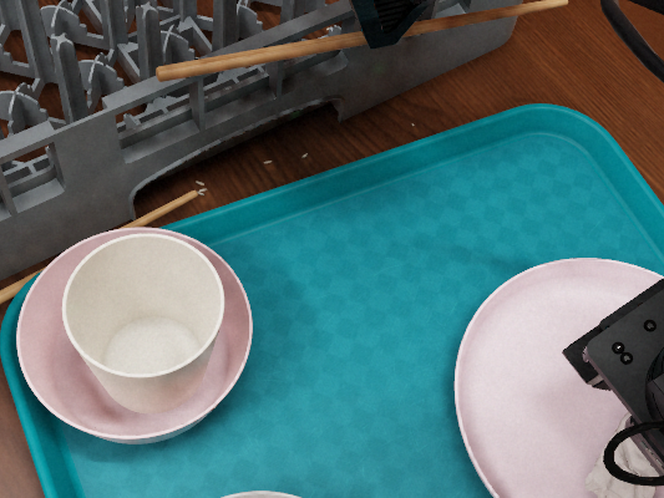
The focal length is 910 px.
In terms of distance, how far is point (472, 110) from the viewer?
633 mm

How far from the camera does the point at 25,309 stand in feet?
1.526

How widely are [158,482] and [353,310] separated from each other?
0.149m

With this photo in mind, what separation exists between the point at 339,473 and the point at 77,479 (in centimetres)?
13.8

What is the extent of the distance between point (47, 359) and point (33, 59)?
19.7cm

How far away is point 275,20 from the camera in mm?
653

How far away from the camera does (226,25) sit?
0.567 metres

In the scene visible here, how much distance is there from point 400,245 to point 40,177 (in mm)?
218

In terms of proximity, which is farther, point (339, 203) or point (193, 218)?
point (339, 203)

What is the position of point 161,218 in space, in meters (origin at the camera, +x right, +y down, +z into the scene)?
(-0.106, -0.019, 0.561)

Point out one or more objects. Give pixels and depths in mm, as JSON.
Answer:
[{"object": "wooden chopstick", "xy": [236, 61], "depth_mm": 454}]

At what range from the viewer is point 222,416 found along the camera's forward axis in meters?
0.498

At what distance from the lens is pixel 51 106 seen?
0.593m

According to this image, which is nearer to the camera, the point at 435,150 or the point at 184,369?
the point at 184,369

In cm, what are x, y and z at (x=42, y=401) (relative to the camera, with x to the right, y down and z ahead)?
(-14.1, 7.5, 44.1)

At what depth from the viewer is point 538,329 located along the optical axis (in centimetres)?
54.4

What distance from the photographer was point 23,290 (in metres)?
0.505

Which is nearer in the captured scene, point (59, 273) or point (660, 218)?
point (59, 273)
